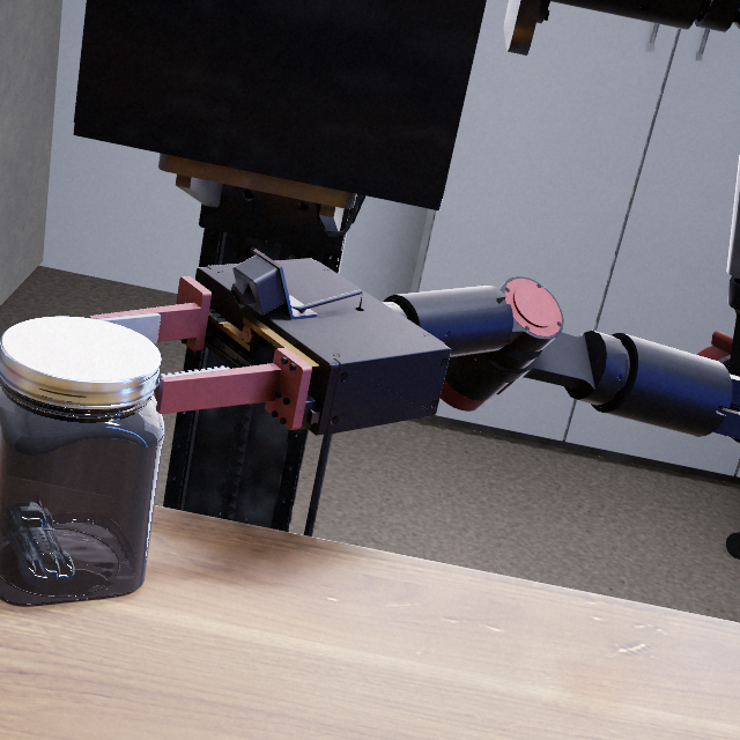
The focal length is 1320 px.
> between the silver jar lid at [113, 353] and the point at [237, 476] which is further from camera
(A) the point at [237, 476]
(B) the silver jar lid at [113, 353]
A
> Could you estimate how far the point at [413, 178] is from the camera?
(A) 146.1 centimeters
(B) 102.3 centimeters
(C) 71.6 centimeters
B
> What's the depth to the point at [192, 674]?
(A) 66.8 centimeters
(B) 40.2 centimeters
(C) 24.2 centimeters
A
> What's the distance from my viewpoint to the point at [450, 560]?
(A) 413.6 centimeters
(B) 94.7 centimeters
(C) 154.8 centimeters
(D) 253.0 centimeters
D
